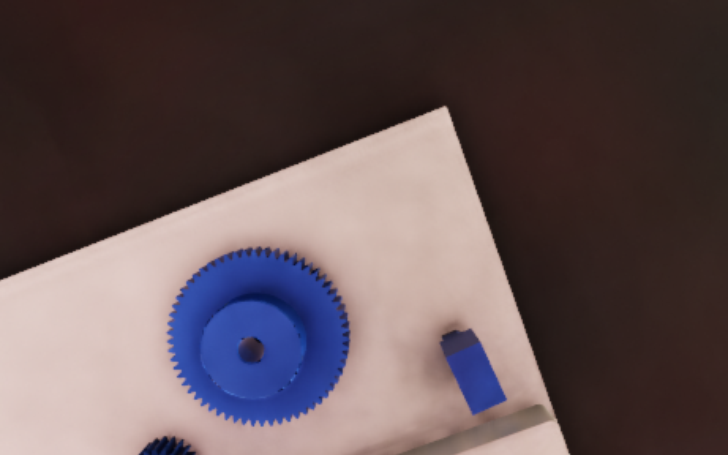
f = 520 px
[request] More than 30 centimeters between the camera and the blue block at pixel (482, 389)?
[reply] no
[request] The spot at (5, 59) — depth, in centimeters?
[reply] 18.7
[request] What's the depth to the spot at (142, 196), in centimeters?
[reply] 19.0
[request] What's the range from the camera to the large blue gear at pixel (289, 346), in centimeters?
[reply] 16.6
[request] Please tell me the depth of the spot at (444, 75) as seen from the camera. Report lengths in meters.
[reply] 0.185
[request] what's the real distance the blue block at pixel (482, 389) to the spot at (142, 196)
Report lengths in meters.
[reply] 0.135
